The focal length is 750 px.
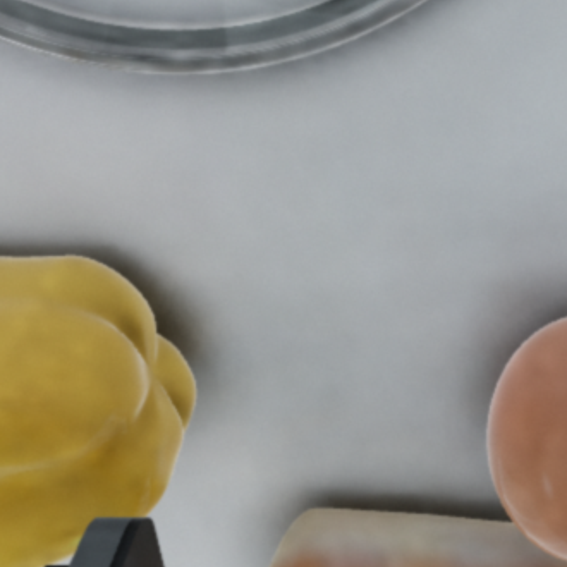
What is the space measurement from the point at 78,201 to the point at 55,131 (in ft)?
0.057

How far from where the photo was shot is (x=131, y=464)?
158 millimetres

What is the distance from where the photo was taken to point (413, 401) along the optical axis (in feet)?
0.653

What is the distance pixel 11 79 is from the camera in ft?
0.531

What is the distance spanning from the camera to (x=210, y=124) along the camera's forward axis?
0.161 metres

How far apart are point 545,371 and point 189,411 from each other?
3.21 inches

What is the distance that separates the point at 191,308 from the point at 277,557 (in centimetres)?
7.2

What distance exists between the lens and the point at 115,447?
0.157 m

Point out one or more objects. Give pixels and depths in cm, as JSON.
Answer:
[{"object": "brown egg", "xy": [550, 437], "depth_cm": 14.9}]

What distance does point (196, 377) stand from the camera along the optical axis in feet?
0.670

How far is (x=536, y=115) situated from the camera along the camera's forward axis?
0.147 m

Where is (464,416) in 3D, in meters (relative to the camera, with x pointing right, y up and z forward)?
(0.048, -0.035, 0.200)

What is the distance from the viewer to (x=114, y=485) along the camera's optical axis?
15.7cm

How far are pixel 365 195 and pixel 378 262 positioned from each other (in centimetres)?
1.8

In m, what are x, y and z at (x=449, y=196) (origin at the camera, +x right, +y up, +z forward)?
(0.037, 0.019, 0.162)
